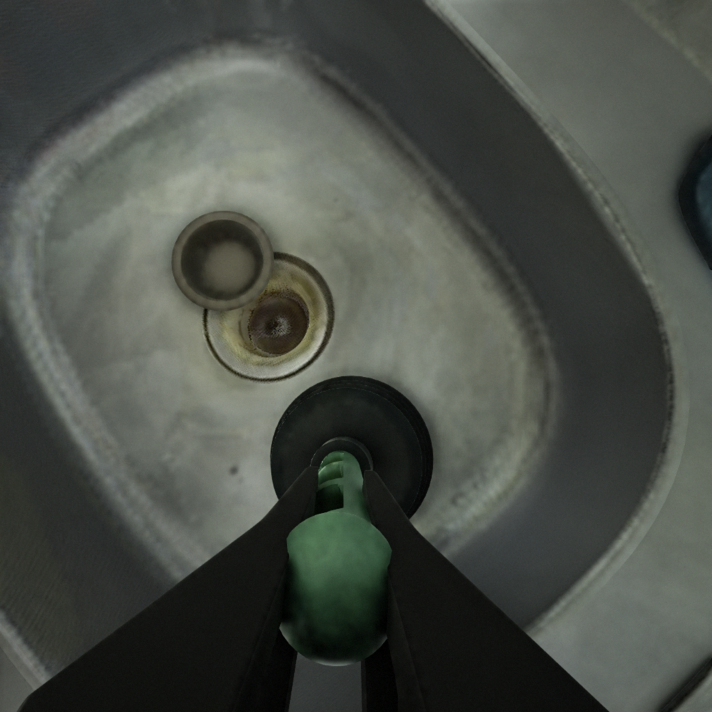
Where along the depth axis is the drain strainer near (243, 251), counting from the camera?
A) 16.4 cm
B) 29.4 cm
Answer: B)
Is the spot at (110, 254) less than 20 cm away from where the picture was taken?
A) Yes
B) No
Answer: B)
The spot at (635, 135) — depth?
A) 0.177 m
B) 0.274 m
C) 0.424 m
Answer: A)
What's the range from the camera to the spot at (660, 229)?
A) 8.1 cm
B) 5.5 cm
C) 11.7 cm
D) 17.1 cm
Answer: D)
